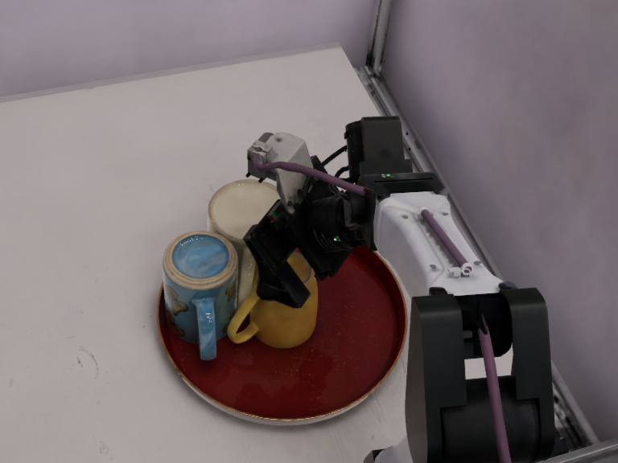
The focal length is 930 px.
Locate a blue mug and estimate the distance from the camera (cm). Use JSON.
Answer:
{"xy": [205, 261], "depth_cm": 105.4}

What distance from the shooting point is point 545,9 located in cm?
105.0

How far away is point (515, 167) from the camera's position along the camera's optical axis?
1192mm

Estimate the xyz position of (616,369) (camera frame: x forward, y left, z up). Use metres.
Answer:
(1.066, -0.352, -0.158)

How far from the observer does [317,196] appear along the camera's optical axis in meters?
0.984

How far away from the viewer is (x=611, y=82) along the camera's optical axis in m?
0.963

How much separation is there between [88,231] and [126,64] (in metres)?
0.315

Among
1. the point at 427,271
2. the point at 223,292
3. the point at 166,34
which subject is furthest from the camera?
the point at 166,34

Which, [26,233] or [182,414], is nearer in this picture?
[182,414]

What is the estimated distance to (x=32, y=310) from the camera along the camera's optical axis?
113.3 cm

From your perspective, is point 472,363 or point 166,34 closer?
point 472,363

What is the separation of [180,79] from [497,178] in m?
0.509

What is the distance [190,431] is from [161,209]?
13.17 inches

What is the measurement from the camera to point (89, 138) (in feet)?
4.360

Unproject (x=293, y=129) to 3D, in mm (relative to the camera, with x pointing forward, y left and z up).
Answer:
(1372, 23, 150)

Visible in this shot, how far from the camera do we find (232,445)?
103.7 centimetres

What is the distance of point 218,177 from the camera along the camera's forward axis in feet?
4.262

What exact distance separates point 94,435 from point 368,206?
1.428 feet
